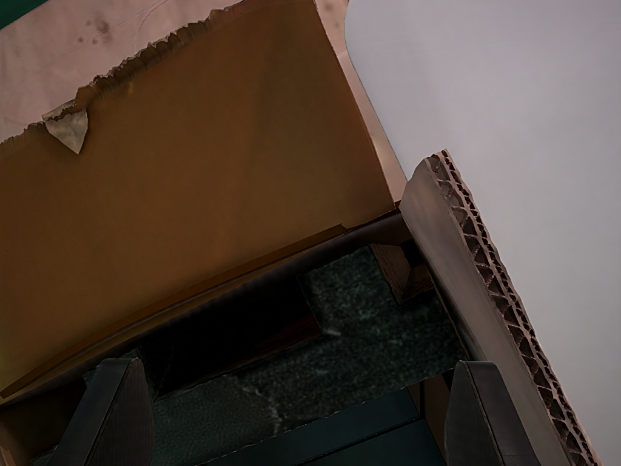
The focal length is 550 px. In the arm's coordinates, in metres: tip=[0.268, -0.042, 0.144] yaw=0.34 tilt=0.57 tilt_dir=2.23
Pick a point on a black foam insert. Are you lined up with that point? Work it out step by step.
Black foam insert: at (280, 346)
Where the gripper would land: (380, 294)
Offset right in the picture ≈ -0.066 m
Offset up in the picture ≈ -0.036 m
Picture right, in the arm's axes = (cos(yaw), sin(yaw)) = (cos(0.34), sin(0.34)) = (0.943, 0.333)
Picture up, in the arm's axes = (-sin(yaw), cos(yaw)) = (-0.333, 0.943)
Move = offset right × picture right + offset up × picture up = -0.066 × (0.943, 0.333) + (-0.036) × (-0.333, 0.943) = (-0.050, -0.056) m
Target = tip + move = (0.268, -0.042) + (-0.050, -0.056) = (0.218, -0.098) m
Length of the move = √((-0.050)² + (-0.056)²) = 0.075 m
Lined up (within 0.02 m)? 0.075 ≥ 0.02, so no
